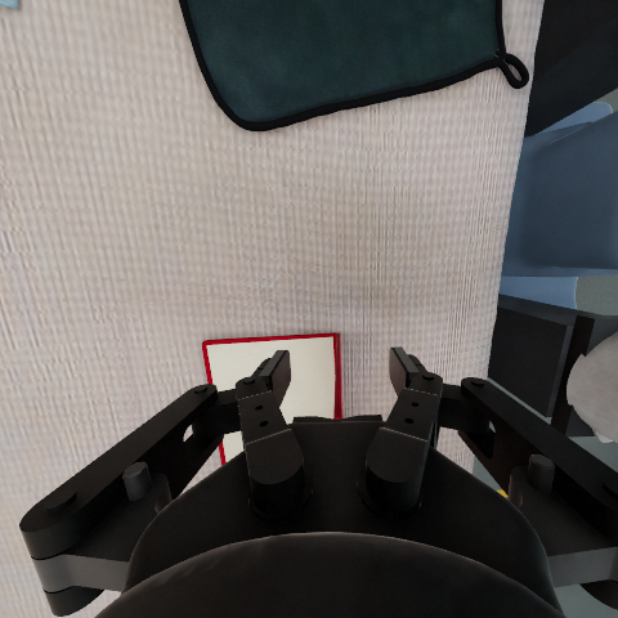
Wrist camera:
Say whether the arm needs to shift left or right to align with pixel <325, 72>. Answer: left
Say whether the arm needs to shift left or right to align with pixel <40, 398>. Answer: left
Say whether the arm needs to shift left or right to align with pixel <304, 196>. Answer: left
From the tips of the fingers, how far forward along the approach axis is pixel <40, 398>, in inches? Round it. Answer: 4
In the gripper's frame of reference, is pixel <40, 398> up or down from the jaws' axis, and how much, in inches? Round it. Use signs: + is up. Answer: -4
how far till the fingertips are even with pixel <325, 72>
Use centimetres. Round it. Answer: 14
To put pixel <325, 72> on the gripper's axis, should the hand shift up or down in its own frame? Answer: up
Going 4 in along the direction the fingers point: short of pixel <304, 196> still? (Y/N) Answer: Y
